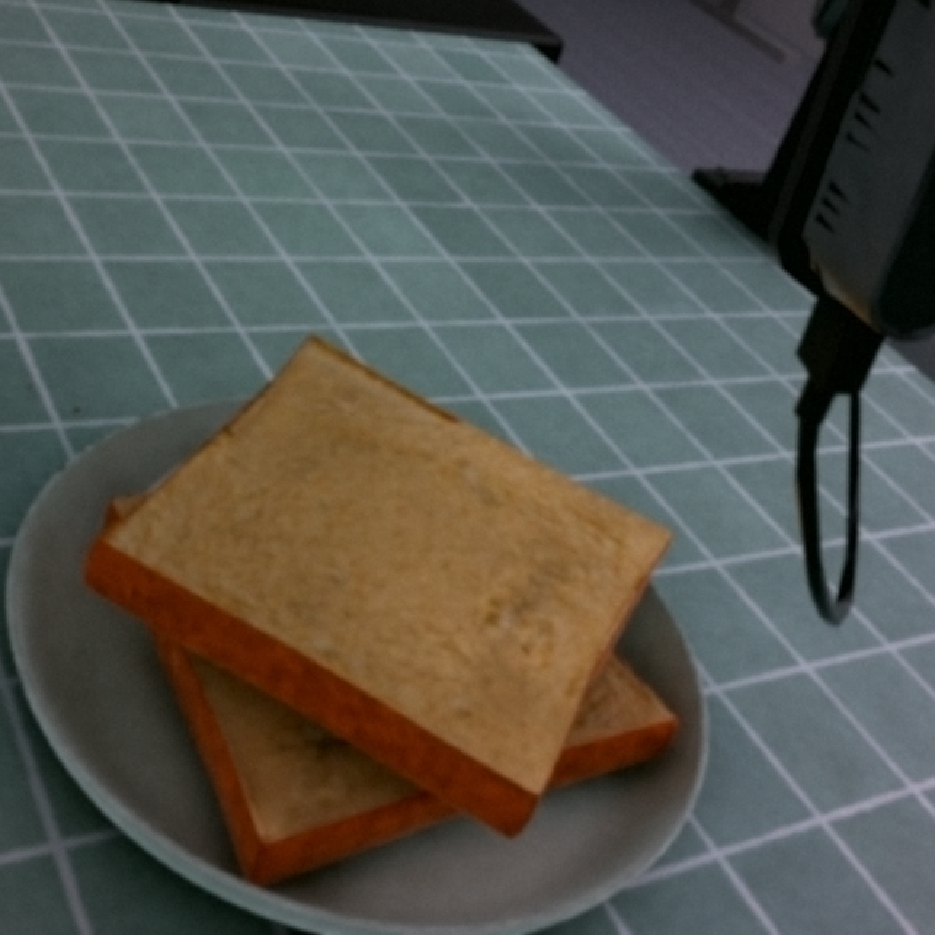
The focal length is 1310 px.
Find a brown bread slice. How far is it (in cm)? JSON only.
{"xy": [426, 650], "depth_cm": 29.0}
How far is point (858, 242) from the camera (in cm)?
20.5
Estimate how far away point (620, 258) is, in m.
0.618
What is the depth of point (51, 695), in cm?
30.1
